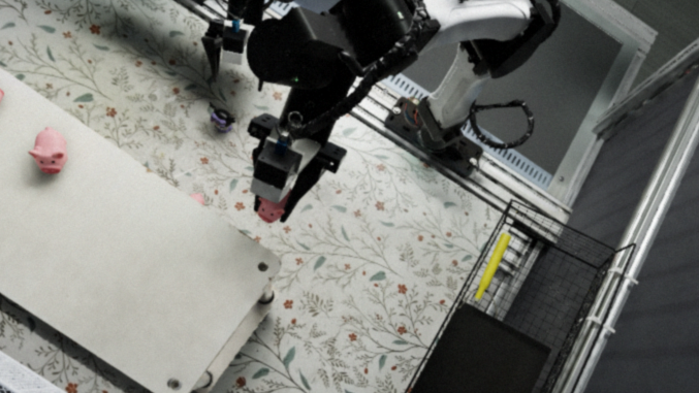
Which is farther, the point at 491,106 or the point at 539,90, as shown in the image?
the point at 539,90

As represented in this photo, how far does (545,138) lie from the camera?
1.186 metres

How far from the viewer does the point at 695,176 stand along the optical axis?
721mm

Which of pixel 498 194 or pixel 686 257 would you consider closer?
pixel 686 257

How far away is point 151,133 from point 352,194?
37.3cm

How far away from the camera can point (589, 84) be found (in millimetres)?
1240

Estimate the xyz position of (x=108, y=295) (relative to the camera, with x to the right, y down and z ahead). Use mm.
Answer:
(-261, 110, 653)

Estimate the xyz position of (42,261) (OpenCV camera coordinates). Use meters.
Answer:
(-0.329, 0.072, 0.655)

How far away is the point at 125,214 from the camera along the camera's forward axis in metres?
0.680

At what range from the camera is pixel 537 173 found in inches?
45.56

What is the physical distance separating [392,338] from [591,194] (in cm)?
48.1

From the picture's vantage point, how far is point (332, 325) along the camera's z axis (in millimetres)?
1011

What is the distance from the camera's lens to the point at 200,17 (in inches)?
46.16

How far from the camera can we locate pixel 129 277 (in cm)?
66.1

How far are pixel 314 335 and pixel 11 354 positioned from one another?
0.466m

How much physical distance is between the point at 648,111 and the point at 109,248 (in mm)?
946

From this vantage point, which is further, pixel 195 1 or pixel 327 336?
pixel 195 1
